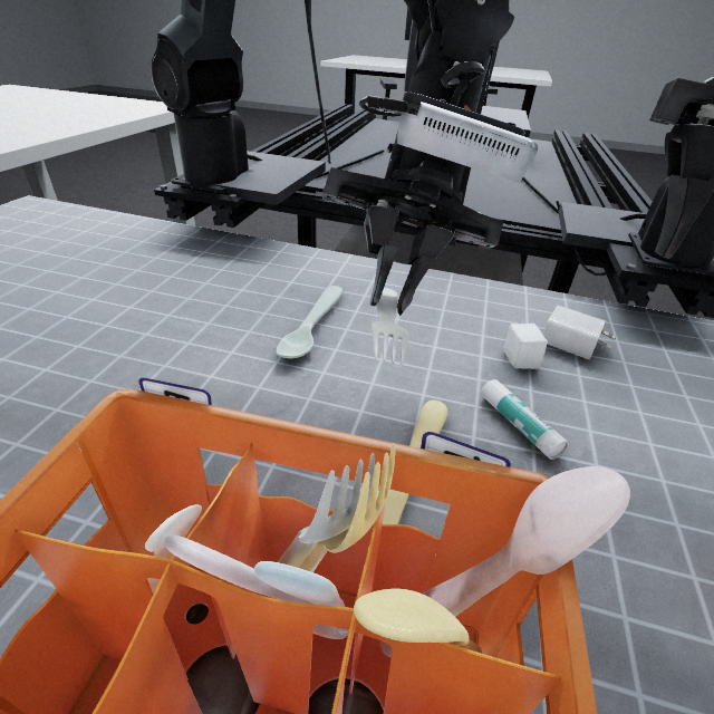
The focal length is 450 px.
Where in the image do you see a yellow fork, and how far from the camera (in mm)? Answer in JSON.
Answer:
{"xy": [357, 524], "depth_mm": 148}

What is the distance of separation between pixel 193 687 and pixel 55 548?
0.119m

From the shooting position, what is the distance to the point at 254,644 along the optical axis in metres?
0.172

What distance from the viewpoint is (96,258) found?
587 mm

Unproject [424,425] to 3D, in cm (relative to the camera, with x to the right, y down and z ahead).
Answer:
(5.5, 5.6, 36.4)

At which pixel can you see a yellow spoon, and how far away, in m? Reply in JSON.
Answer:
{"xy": [376, 609], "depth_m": 0.118}

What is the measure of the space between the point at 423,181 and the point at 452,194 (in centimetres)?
2.6

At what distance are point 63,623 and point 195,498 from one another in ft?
0.238

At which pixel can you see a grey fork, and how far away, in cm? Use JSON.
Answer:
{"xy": [299, 548], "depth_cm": 19.3}

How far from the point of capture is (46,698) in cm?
19.3

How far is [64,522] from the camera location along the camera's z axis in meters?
0.291

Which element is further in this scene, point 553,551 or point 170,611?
point 170,611

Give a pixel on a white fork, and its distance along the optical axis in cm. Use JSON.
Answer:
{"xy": [399, 333], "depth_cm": 28.9}

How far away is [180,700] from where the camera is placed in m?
0.173

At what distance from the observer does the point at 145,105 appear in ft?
4.360

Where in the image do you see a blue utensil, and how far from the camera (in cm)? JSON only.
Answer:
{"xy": [289, 581], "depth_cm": 11.5}

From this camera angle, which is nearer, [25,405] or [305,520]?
[305,520]

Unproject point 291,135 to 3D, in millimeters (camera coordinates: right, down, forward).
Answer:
(-139, -471, 957)

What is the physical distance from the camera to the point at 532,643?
0.814ft

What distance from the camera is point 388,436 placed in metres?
0.364

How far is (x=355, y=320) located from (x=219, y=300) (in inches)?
6.31

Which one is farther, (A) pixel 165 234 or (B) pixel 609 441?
(A) pixel 165 234
